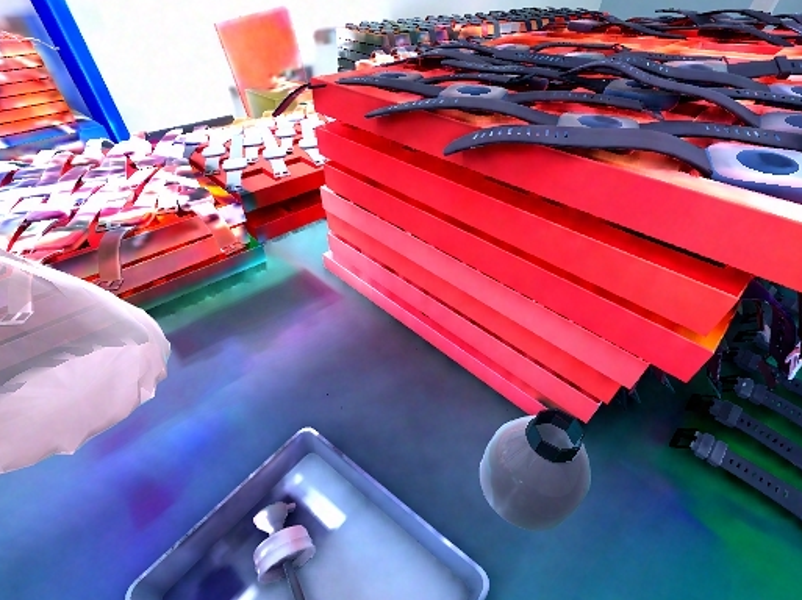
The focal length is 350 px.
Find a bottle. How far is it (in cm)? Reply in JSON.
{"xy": [530, 467], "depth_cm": 21.3}
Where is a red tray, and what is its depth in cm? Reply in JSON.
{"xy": [544, 382], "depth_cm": 28.5}
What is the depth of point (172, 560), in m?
0.217
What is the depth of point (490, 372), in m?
0.319
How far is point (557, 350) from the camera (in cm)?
26.1
